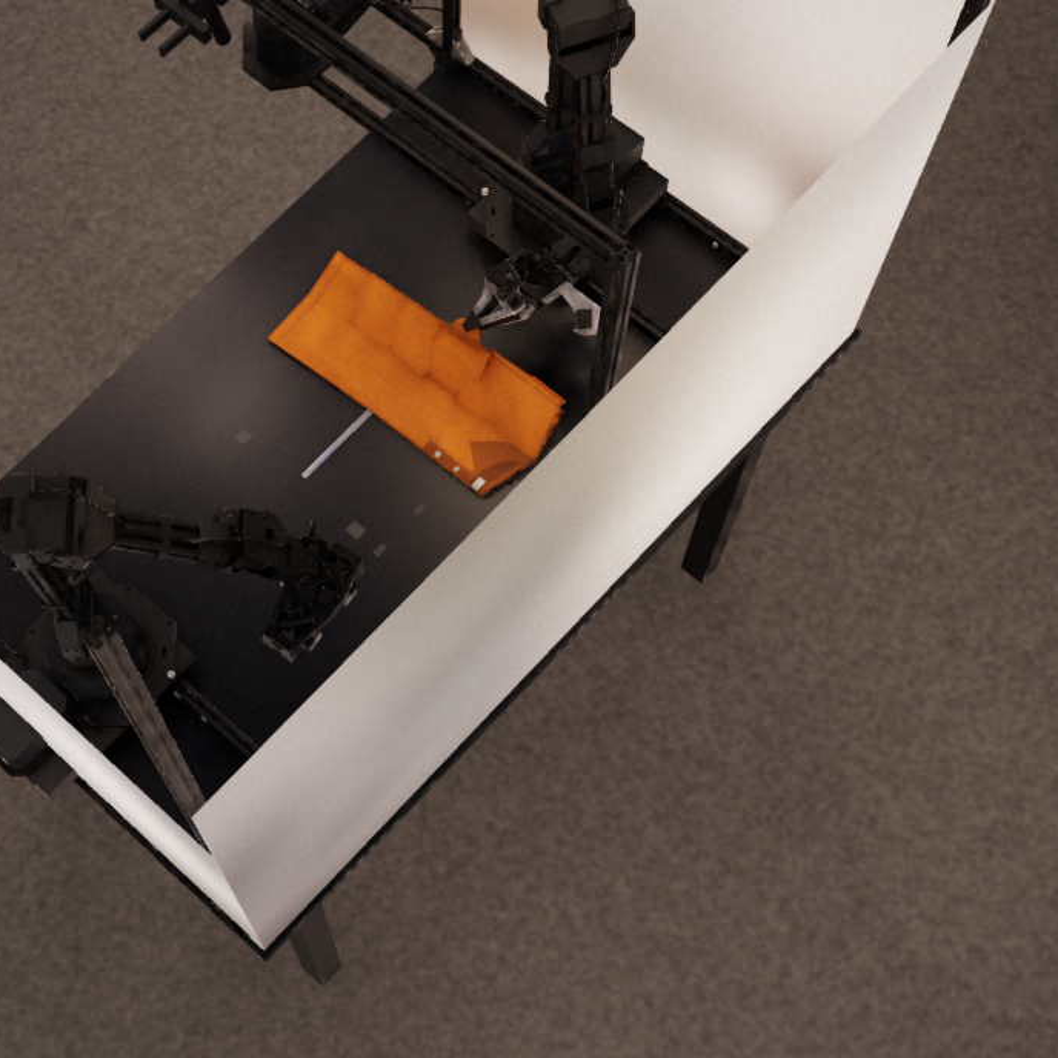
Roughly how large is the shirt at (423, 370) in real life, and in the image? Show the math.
True size ≈ 42.1 cm
Edge pixels: (312, 288), (538, 455)
Size in the image = √((538 - 312)² + (455 - 288)²) = 281 px
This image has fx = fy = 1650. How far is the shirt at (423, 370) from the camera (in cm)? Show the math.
Depth = focal length · true size / size in the image = 1650 · 42.1 / 281 = 247.2 cm
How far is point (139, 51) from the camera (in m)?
3.499
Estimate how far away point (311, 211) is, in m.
2.463
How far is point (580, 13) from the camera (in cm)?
195.0
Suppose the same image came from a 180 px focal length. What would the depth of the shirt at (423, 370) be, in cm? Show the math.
Depth = focal length · true size / size in the image = 180 · 42.1 / 281 = 27.0 cm
